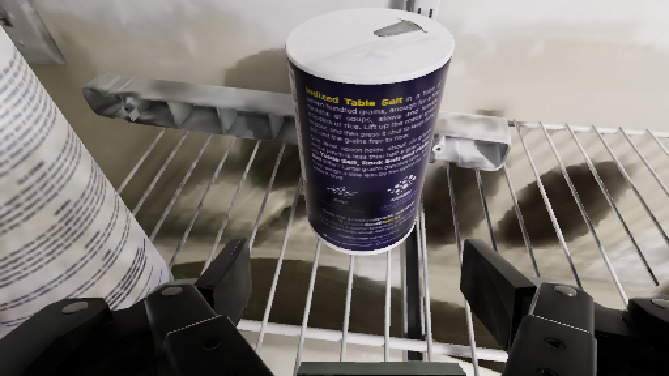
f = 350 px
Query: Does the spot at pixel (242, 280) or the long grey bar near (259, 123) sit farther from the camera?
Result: long grey bar near (259, 123)
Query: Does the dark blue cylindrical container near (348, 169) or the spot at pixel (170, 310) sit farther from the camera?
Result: dark blue cylindrical container near (348, 169)
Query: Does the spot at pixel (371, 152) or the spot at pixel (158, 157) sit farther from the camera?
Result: spot at pixel (158, 157)
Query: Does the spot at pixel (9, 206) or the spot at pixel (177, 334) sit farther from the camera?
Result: spot at pixel (9, 206)
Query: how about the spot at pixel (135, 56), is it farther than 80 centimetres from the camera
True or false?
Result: False.
